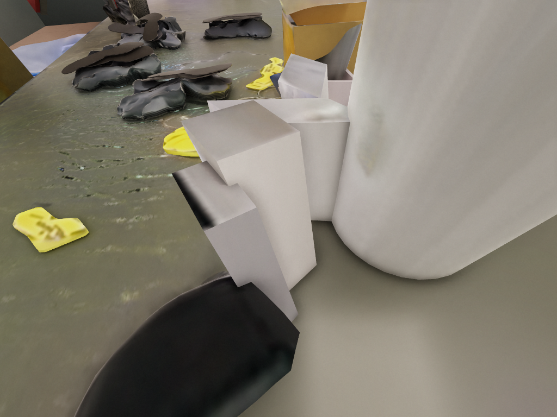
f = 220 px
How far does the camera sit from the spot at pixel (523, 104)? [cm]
In this image, the depth of the spot at pixel (523, 104) is roughly 6.3cm.
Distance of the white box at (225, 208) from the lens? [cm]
Along the camera's viewing axis, the white box at (225, 208) is 9.2cm out.
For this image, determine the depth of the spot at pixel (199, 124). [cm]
From where the picture was taken, the spot at pixel (199, 124) is about 10.9cm away.
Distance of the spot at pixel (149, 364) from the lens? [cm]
From the viewpoint of this photo, the spot at pixel (149, 364) is 7.9cm away.
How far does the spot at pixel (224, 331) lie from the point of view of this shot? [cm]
By my estimate, the spot at pixel (224, 331) is 8.7cm from the camera.
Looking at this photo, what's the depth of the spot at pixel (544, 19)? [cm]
The range from the camera to the spot at pixel (544, 19) is 5.2cm.
